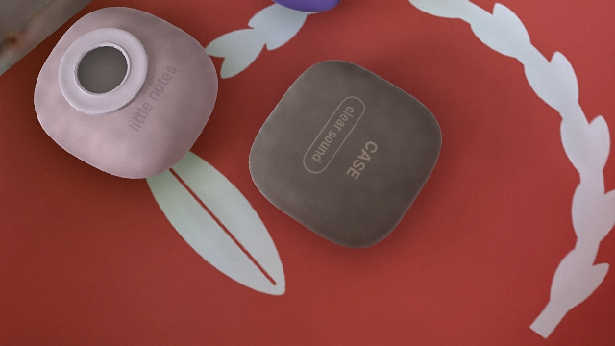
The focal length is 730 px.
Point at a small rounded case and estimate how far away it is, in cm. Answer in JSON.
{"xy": [328, 181], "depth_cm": 20.7}
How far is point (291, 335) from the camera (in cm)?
22.1
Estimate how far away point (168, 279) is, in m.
0.229
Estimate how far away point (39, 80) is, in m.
0.224
